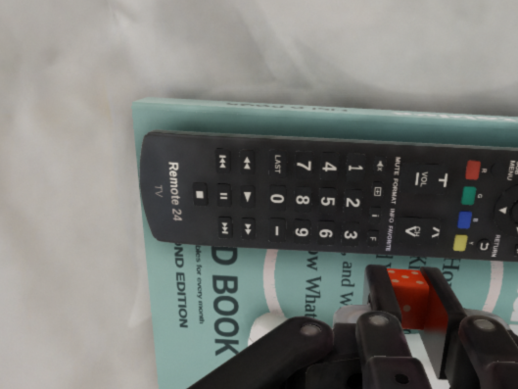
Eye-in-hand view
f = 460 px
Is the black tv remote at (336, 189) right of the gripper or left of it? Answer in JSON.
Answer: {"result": "left"}
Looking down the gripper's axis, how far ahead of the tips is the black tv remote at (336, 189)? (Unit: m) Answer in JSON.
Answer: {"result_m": 0.031}
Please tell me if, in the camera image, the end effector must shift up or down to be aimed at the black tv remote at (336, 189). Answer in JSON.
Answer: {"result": "up"}
